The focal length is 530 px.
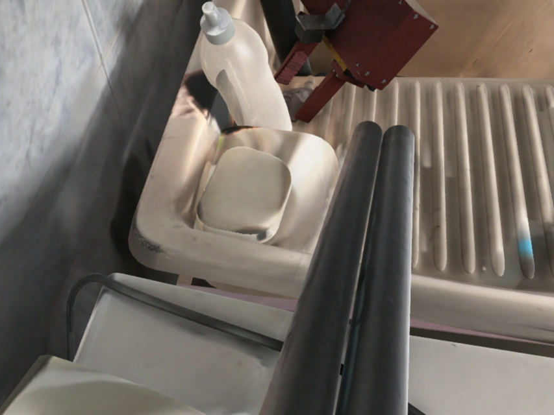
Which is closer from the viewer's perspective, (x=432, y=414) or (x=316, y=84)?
(x=432, y=414)

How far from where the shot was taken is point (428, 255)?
51.0 centimetres

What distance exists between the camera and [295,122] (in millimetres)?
633

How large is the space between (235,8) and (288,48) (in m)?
0.10

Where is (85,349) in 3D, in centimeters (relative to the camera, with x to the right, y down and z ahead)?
(-11.4, 8.5, 31.5)

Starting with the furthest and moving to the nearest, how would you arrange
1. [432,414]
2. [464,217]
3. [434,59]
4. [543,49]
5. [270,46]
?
[434,59] > [543,49] > [270,46] > [464,217] > [432,414]

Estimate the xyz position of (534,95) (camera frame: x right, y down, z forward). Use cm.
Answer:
(30.6, -13.3, 64.2)

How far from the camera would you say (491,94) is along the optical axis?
0.65 meters

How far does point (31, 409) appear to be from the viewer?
249mm

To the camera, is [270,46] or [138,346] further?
[270,46]

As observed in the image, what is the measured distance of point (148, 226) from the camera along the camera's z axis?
0.41 meters

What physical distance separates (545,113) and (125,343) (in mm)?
537

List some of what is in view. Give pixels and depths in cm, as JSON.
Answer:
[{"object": "black tube", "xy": [304, 393], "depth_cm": 24.3}, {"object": "soap bar", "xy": [258, 205], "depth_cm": 44.6}, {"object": "black power cord", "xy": [71, 335], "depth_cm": 39.9}]

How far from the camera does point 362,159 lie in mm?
493

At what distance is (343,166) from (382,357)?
249 millimetres

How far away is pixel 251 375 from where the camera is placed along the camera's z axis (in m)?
0.31

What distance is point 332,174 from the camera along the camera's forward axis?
51.0 cm

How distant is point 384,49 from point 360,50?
2.7cm
